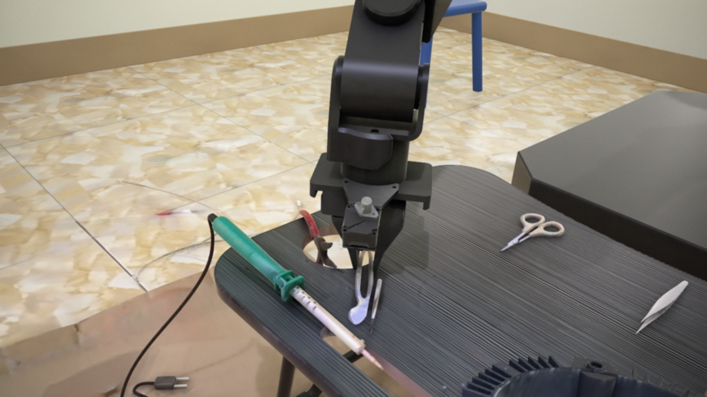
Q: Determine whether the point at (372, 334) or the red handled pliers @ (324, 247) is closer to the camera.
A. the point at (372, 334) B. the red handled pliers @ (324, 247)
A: A
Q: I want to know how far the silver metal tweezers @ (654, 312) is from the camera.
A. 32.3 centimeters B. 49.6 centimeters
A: B
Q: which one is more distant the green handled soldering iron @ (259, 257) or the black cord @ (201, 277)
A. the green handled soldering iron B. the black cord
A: B
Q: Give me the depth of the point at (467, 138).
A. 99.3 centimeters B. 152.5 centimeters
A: B
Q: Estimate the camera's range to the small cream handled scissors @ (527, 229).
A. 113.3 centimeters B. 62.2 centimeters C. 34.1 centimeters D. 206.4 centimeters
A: B
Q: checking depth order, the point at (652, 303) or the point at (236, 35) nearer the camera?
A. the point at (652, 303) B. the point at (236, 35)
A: A
